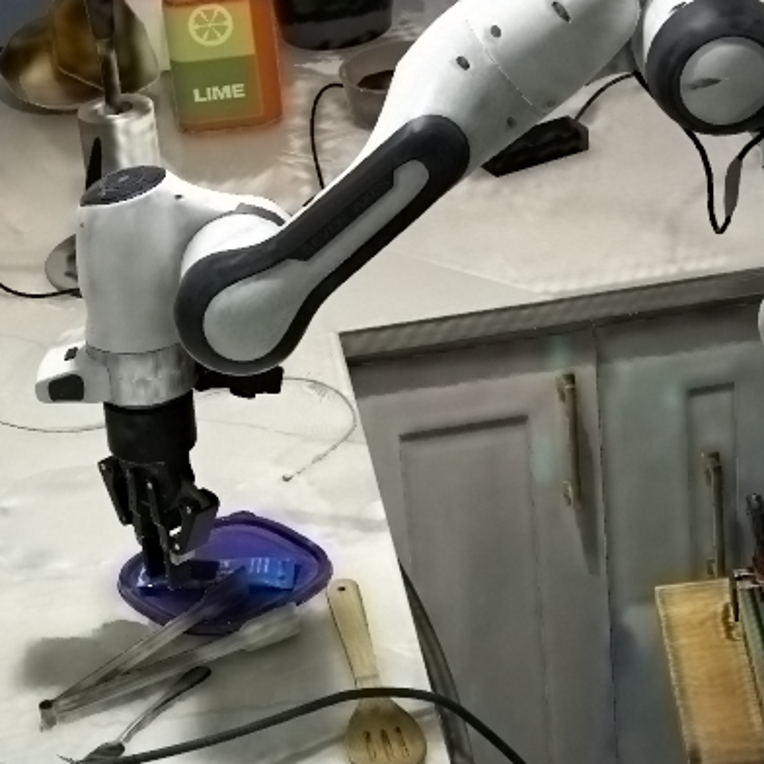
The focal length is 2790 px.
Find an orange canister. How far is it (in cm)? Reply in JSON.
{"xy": [205, 43], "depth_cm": 330.0}
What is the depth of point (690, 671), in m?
2.59
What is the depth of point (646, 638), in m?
3.10
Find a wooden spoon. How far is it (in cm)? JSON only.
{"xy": [365, 716], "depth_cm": 225.4}
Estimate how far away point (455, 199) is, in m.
3.09
